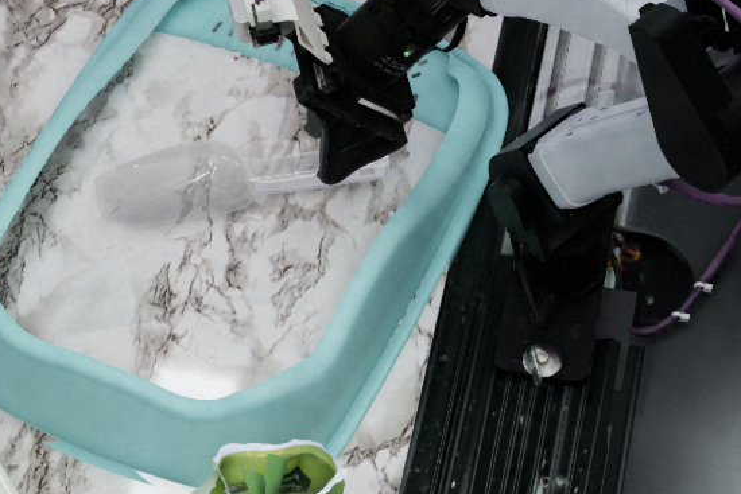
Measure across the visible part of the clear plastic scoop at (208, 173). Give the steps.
Actual size ≈ 5.8 cm
Opposite edges: (203, 139), (216, 215)
Size in pixels = √((216 − 203)² + (215 − 139)²) = 77 px
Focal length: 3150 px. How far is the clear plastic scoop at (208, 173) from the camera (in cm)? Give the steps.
Depth = focal length × actual size / size in pixels = 3150 × 5.8 / 77 = 237.3 cm
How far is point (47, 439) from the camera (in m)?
2.270
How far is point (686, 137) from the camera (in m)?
2.033
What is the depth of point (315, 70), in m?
2.262
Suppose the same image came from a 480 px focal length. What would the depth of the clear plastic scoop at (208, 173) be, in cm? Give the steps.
Depth = focal length × actual size / size in pixels = 480 × 5.8 / 77 = 36.2 cm
